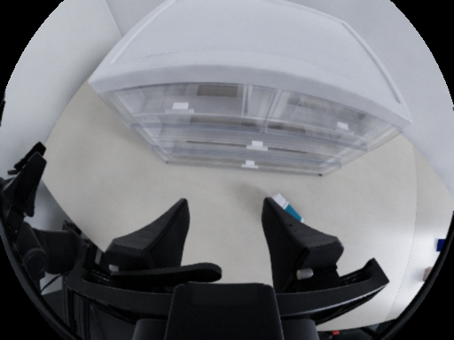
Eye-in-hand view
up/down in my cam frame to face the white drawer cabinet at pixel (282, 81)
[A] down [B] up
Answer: B
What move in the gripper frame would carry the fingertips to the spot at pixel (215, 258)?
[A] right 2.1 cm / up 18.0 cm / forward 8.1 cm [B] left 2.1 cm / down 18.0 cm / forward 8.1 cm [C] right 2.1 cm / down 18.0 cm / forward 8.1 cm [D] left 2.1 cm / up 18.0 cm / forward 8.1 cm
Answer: B
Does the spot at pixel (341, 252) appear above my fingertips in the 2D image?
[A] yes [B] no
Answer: B
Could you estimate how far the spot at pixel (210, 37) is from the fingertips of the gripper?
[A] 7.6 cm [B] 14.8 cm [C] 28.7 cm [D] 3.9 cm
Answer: B
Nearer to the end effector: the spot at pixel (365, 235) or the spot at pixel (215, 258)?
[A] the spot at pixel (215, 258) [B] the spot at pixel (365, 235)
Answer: A
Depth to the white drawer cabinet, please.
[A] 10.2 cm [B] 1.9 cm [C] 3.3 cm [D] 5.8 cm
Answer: A
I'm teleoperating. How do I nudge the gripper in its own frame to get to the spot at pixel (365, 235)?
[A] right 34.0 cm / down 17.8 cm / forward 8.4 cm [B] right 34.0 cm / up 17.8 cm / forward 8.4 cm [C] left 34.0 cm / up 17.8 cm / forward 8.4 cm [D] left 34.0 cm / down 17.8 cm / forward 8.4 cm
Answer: A
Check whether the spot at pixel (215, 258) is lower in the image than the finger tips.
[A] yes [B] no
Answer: A
